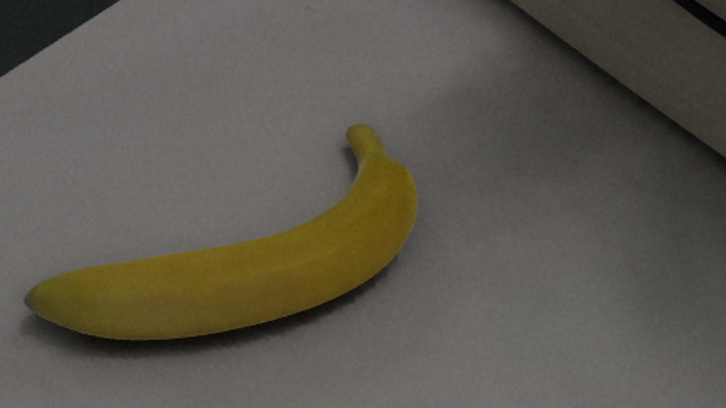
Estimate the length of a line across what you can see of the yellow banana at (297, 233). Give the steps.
Actual span ≈ 16.7 cm
Endpoints: (95, 335), (411, 177)
Apparent span = sqrt((411 - 95)^2 + (335 - 177)^2) = 353 px
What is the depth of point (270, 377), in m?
0.408
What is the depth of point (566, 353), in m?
0.442
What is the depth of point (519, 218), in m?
0.490
